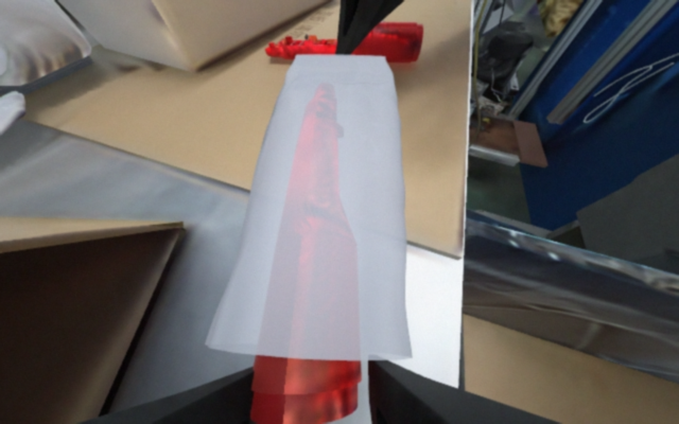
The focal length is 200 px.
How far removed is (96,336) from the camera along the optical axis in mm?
86

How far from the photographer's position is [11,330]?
86 mm

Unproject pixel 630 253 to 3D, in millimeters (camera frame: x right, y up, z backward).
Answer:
(552, -79, -378)

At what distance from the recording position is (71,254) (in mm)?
105

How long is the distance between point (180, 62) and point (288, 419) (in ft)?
0.99

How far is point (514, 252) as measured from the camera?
0.17 meters

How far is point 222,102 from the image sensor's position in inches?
7.22

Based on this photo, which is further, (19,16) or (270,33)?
(270,33)

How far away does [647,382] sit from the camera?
0.943 feet

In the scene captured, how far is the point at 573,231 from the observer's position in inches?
20.43

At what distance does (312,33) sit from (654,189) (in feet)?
2.20

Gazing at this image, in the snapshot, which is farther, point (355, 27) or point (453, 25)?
point (453, 25)

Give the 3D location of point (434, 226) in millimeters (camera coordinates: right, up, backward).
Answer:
(55, -8, -115)

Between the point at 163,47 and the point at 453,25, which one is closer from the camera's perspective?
the point at 163,47

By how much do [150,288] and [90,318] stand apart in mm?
24

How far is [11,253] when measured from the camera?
0.343ft

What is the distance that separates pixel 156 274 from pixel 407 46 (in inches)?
10.92

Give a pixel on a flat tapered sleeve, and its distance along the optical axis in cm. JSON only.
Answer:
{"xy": [310, 247], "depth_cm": 5.9}
